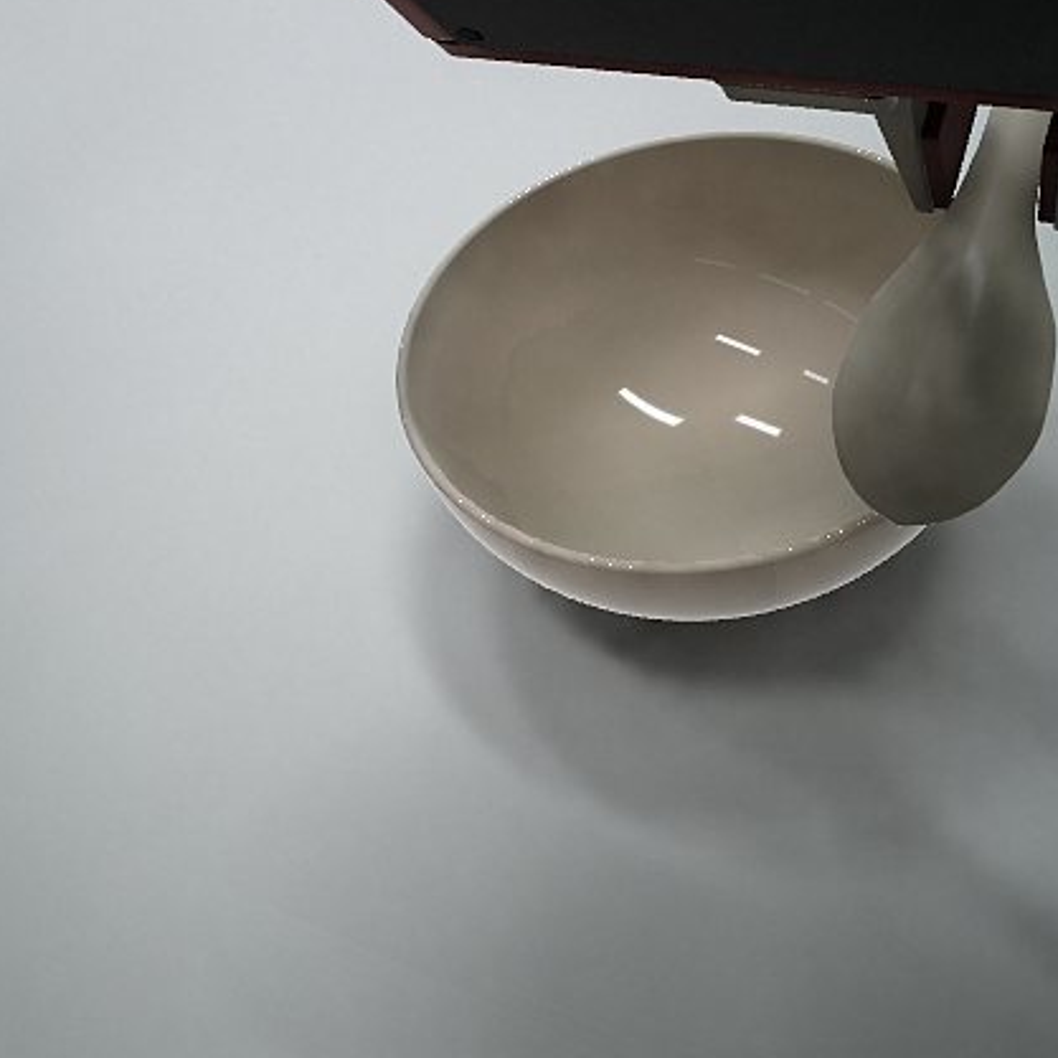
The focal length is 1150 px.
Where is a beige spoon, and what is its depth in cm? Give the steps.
Position in the image: (983, 386)
Opposite edges: (891, 277), (1055, 359)
Apparent size = sqrt((1055 - 891)**2 + (359 - 277)**2) = 183 px
Real size ~ 3.2 cm
Depth = focal length * real size / apparent size = 1150 * 3.2 / 183 = 20.1 cm
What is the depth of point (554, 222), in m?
0.348
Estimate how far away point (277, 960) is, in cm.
28.3
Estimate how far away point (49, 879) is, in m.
0.314
